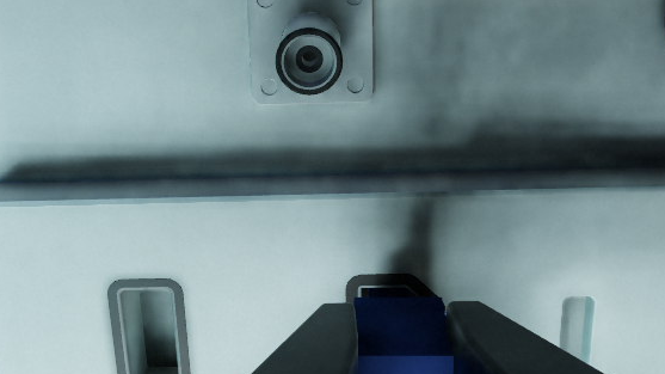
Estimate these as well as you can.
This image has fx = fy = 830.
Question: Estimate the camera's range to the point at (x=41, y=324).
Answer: Approx. 124 mm.

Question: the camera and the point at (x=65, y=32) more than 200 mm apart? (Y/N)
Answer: N.

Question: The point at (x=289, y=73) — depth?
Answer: Approx. 105 mm.

